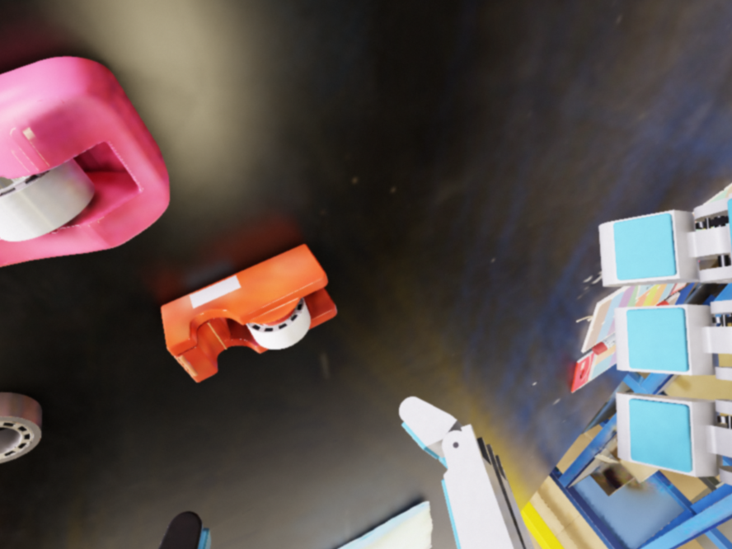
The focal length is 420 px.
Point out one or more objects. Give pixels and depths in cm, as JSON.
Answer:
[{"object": "white cylinder", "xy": [41, 198], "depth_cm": 13.9}]

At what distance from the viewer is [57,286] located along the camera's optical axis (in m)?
0.208

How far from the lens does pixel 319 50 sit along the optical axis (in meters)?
0.197

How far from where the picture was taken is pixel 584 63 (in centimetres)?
27.9

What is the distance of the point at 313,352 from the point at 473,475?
0.583 feet

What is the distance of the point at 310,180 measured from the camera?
0.237 meters

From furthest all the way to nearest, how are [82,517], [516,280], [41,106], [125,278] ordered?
1. [516,280]
2. [82,517]
3. [125,278]
4. [41,106]

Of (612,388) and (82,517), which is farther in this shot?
(612,388)

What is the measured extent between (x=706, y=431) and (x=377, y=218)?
7.81 inches

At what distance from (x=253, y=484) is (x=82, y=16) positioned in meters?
0.411

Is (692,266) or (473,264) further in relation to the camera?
(473,264)

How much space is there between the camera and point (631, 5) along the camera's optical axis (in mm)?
267

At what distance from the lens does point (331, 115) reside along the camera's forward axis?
220mm

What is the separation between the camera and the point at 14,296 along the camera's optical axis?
0.662ft

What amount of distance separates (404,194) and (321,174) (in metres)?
0.063

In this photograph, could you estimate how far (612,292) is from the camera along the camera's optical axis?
561 mm

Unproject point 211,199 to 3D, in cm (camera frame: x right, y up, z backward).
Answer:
(-7.9, 3.8, -21.7)

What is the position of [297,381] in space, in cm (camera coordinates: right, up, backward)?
(-5.7, -9.0, -35.0)
